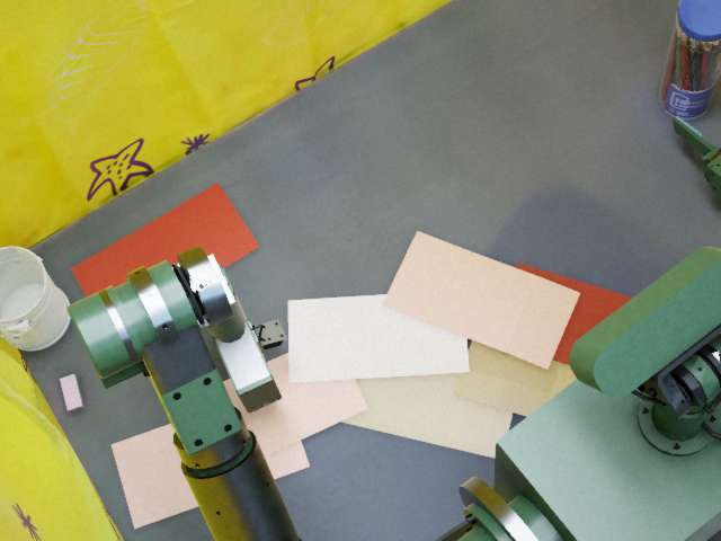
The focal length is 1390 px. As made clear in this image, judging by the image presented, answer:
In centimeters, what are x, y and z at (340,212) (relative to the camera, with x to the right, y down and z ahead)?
(-2.5, -7.4, 177.5)

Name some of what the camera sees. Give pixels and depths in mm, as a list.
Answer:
- white envelope [377,333]: 1706 mm
- peach envelope [472,294]: 1712 mm
- beige envelope [417,404]: 1669 mm
- blue-lidded container [692,92]: 1720 mm

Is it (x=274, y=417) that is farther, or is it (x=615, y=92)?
(x=615, y=92)

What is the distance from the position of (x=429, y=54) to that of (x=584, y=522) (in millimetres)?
857

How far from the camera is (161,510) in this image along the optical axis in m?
1.645

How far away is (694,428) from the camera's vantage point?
1156mm

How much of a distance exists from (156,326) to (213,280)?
2.20 inches

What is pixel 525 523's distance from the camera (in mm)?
1217

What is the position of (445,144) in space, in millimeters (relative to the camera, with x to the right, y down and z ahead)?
(110, -163, 1799)

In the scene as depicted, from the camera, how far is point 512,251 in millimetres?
1736

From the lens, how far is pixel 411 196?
5.825 ft

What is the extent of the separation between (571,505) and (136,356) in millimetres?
387

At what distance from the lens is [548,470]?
118.0 cm

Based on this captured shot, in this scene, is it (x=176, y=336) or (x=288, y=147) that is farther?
(x=288, y=147)

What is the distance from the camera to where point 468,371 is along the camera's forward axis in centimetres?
167.5

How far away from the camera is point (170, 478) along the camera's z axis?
1.659m

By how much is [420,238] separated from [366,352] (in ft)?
0.540

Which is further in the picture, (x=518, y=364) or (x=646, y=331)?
(x=518, y=364)
